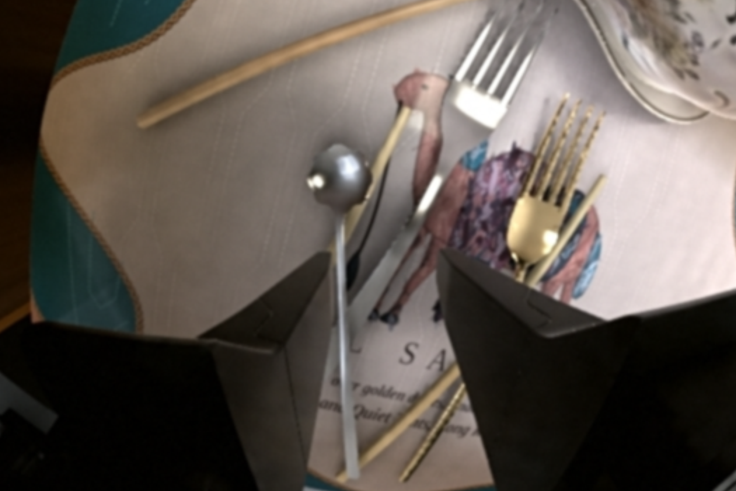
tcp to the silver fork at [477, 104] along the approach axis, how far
roughly 0.06 meters
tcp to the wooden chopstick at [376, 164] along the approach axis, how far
roughly 0.06 meters
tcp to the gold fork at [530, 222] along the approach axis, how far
roughly 0.05 meters
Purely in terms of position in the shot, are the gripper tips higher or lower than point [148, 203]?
lower
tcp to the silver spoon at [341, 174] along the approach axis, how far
roughly 0.06 meters
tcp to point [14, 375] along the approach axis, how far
roughly 0.05 meters
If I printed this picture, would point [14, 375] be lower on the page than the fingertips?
yes
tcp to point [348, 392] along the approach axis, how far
roughly 0.03 meters
